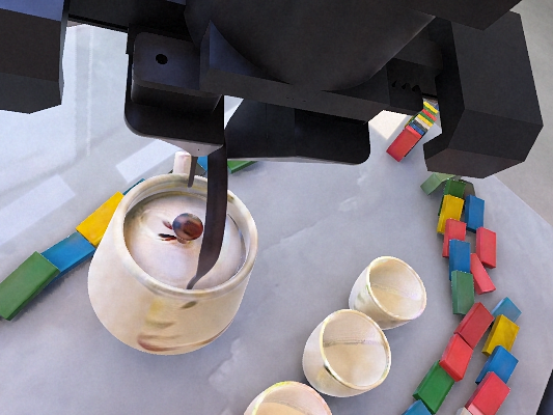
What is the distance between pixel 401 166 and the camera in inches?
21.42

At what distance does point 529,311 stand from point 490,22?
48.3 cm

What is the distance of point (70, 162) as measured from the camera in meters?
0.383

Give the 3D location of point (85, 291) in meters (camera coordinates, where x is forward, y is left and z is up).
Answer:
(0.327, 0.140, -0.061)

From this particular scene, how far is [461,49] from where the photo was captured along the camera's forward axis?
5.48 inches

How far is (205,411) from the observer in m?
0.310

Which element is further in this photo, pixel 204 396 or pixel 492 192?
pixel 492 192

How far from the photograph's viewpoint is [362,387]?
305mm

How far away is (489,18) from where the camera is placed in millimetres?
85

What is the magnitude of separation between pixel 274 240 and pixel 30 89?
32.2 cm

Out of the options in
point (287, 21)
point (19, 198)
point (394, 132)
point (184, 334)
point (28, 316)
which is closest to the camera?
point (287, 21)

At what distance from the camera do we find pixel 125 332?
0.252m

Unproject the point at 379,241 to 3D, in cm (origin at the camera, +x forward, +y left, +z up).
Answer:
(46.0, -10.7, -3.5)

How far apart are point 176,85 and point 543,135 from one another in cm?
198.0

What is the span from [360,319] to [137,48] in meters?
0.281

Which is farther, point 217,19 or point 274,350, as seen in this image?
point 274,350

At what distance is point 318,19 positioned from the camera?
85mm

